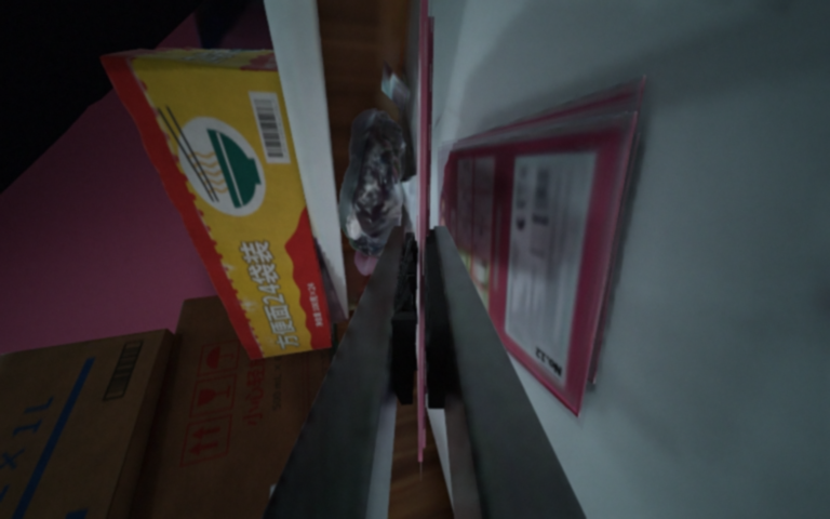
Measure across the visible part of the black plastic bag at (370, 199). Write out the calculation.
True size ≈ 22.2 cm
Edge pixels: (365, 256), (379, 111)
Size in the image = √((379 − 365)² + (256 − 111)²) = 146 px
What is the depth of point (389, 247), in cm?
6.9
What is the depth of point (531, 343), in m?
0.17
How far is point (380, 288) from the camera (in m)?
0.05
